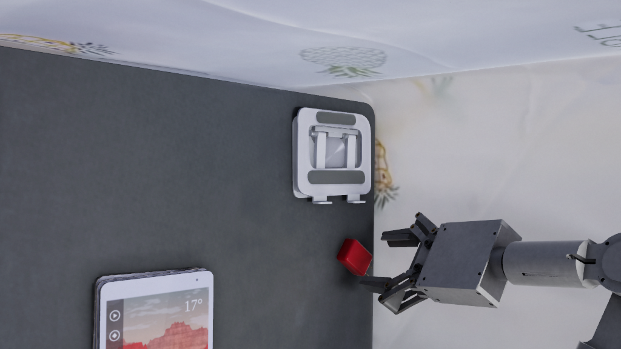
which is nearer, the red plug charger at x=352, y=251 or point x=40, y=80 Answer: Point x=40, y=80.
What's the z-distance of point x=479, y=226 from the camera in millimetres? Answer: About 682 millimetres.
Depth estimate for the white folded tablet stand at x=316, y=170, please. (in millimetres) Answer: About 788 millimetres.
